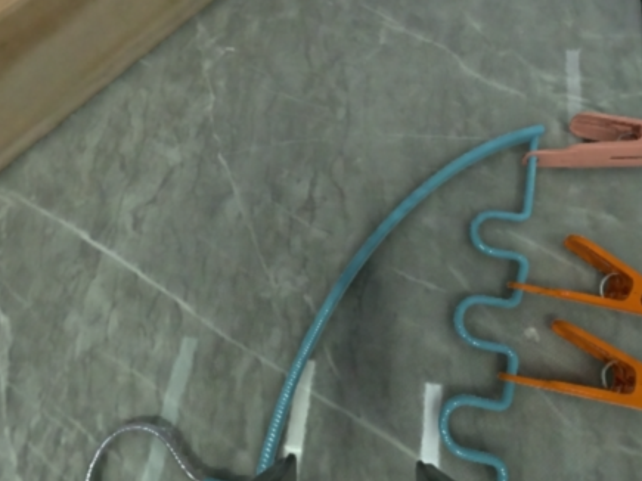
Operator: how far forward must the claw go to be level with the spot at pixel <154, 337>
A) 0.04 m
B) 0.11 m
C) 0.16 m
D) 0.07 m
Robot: D)
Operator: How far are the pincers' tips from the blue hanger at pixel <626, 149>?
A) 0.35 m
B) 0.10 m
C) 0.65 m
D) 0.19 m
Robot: D)
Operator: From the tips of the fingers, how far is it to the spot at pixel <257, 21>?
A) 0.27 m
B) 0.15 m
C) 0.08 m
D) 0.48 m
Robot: A)
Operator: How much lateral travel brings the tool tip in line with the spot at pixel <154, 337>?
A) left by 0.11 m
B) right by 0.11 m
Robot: A)
